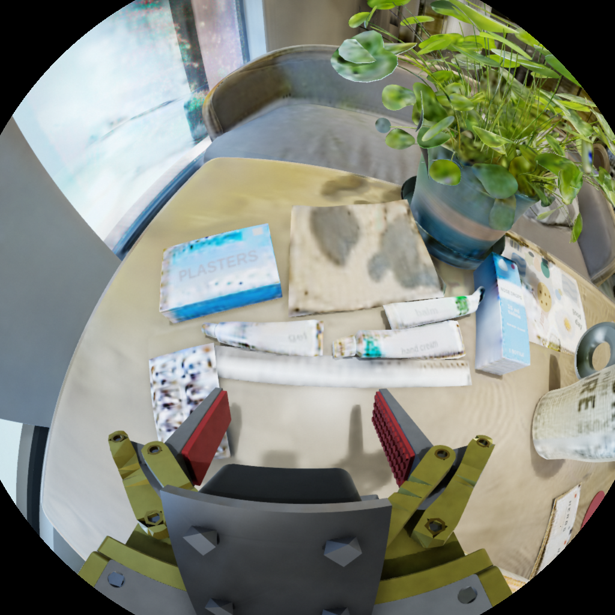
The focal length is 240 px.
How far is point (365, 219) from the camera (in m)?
0.213
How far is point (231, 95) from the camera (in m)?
0.684
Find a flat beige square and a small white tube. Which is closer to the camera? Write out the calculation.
Flat beige square: at (374, 271), depth ≈ 21.8 cm
Small white tube: at (304, 340), depth ≈ 19.7 cm
Comparison: 19.7 < 21.8
Closer: small white tube
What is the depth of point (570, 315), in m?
0.209
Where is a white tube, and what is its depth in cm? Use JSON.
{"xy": [454, 306], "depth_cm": 20.0}
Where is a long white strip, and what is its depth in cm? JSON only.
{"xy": [290, 375], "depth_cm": 18.6}
